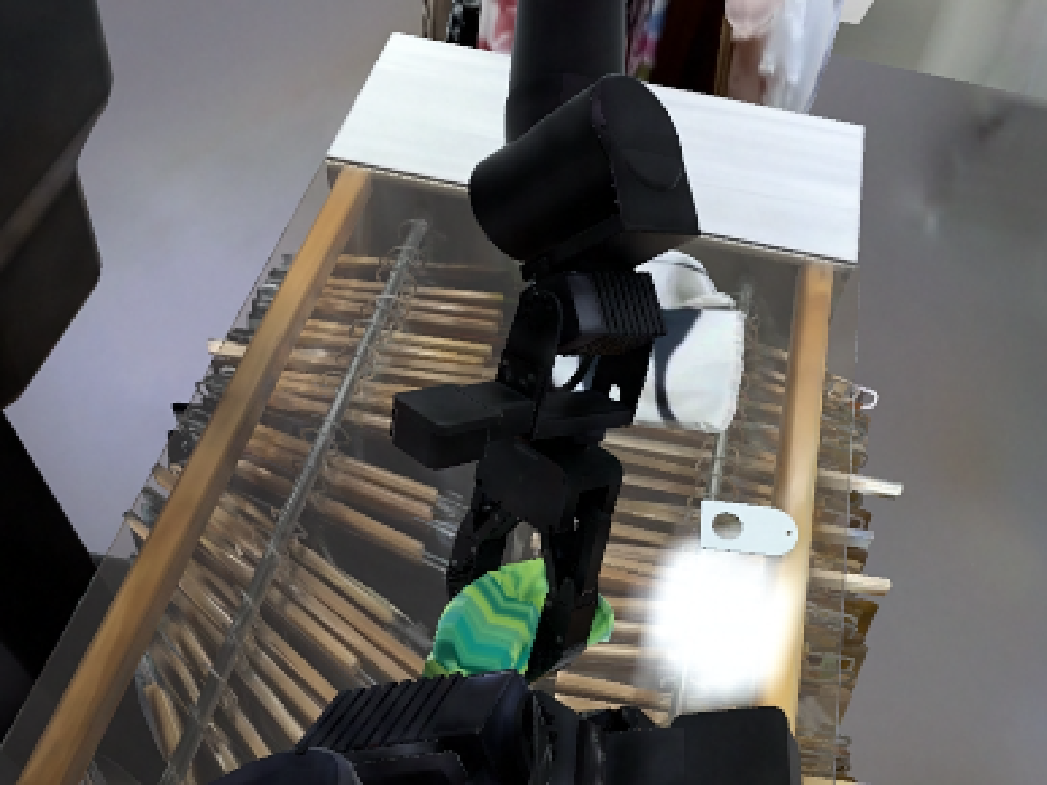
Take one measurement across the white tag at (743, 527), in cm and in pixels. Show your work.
True size ~ 8.8 cm
Endpoints: (701, 523), (797, 534)
Size in the image = sqrt((797 - 701)**2 + (534 - 523)**2) = 97 px
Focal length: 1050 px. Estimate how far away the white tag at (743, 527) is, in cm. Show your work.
Distance = focal length * true size / size in the image = 1050 * 8.8 / 97 = 95.3 cm
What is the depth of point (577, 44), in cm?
67.1
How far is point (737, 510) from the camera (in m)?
0.95
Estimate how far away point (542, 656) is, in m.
0.69
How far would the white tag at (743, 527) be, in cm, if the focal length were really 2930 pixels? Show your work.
Distance = focal length * true size / size in the image = 2930 * 8.8 / 97 = 265.8 cm
